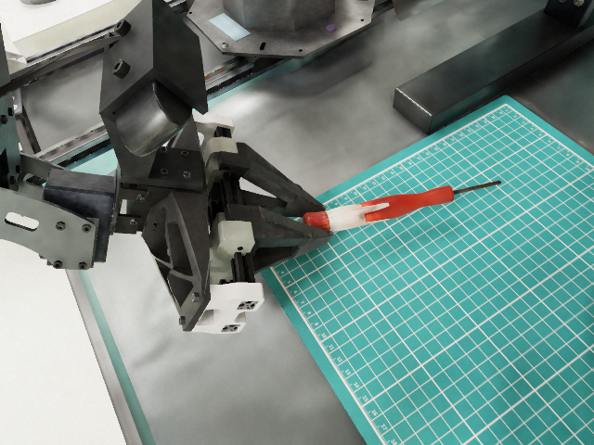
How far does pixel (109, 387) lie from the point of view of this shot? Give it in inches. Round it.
Roughly 12 inches
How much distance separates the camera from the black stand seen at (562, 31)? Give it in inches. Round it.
Roughly 17 inches
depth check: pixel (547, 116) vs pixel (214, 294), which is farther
Pixel (547, 116)
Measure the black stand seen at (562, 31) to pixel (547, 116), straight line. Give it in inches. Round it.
Roughly 4 inches
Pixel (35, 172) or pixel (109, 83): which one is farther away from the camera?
Pixel (35, 172)
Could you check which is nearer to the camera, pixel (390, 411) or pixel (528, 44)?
Pixel (390, 411)
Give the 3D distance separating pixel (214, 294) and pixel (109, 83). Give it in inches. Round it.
Roughly 4 inches
